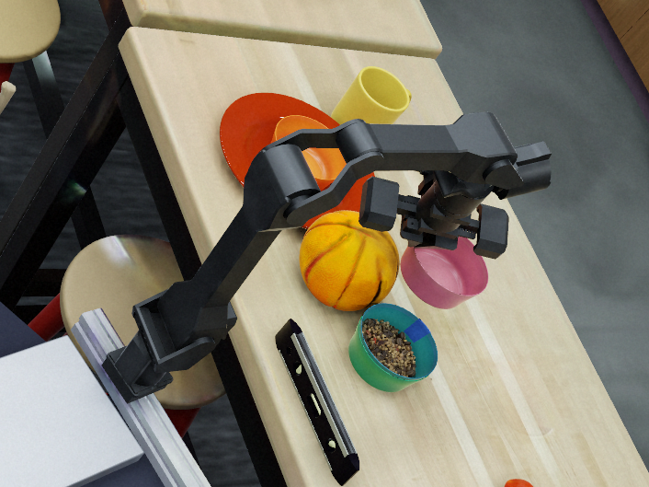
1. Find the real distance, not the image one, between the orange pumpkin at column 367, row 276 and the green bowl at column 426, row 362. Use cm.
14 centimetres
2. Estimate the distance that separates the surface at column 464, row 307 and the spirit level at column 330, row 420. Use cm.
40 centimetres
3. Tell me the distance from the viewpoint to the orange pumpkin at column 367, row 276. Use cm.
188 centimetres
